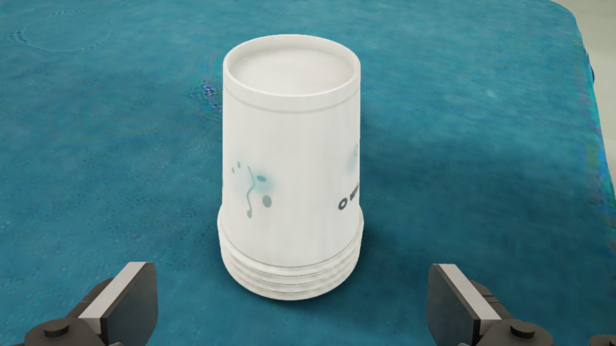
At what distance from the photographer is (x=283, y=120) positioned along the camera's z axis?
0.16 m

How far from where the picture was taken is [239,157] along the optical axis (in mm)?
182

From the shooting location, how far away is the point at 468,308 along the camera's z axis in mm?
114

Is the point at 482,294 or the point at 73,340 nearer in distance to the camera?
the point at 73,340

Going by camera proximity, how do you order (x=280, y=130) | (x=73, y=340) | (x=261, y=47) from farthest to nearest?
(x=261, y=47), (x=280, y=130), (x=73, y=340)

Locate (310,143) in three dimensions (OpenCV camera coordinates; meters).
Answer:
(0.001, -0.011, 0.170)

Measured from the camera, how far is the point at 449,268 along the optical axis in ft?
0.46

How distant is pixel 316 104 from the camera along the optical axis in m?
0.16

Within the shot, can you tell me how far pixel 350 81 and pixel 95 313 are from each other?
0.362 ft

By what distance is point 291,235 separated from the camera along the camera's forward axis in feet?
0.64

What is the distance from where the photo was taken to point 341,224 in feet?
0.67

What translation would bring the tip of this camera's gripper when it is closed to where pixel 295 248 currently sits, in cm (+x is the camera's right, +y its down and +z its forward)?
(-0.1, -0.4, 4.6)

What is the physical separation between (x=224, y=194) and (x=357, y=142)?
6.3 cm

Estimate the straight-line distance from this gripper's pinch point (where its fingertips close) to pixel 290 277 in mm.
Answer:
58

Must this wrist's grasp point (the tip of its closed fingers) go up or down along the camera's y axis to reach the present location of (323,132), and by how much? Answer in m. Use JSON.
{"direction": "up", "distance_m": 0.051}

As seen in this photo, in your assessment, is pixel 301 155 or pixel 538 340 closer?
pixel 538 340

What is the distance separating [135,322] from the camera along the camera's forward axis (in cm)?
12.6

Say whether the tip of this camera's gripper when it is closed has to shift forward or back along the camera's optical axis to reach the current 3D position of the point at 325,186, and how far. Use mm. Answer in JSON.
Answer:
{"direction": "forward", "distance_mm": 32}

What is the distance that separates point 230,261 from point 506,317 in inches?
5.36

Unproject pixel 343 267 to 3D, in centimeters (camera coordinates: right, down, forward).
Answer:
(1.7, 4.5, 22.2)

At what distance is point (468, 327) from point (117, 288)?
9.0cm

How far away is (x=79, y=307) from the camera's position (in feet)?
0.39

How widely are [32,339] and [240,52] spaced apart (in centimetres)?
12.9

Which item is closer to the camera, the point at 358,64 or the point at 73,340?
the point at 73,340

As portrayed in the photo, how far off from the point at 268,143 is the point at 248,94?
0.02m

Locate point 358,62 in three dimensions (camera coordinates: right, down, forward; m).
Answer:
(0.019, -0.043, 0.180)

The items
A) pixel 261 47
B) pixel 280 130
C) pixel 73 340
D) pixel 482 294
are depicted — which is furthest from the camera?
pixel 261 47
